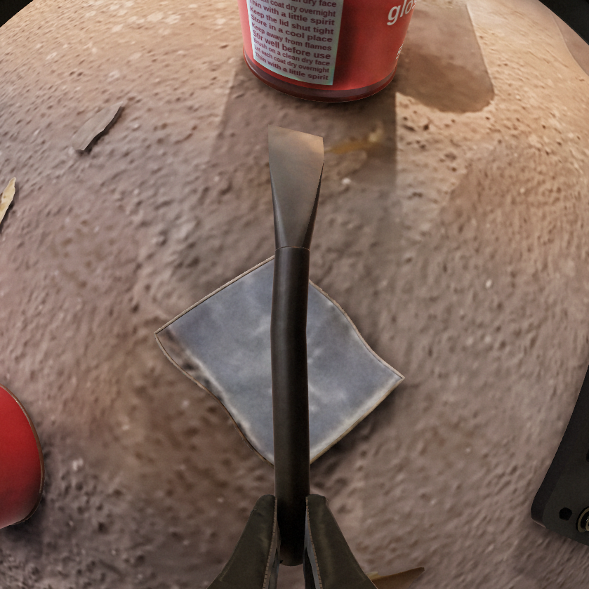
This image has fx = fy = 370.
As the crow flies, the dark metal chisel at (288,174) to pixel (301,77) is 3.5 inches.
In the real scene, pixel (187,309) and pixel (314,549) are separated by 4.2 inches, point to point.
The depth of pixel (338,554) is 2.4 inches.
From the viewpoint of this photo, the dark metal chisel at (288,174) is 4.1 inches away.
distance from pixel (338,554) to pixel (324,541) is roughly 0.2 inches
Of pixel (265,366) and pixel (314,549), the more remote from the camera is pixel (265,366).
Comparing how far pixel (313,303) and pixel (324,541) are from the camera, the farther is pixel (313,303).
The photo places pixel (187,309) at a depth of 5.7 inches.
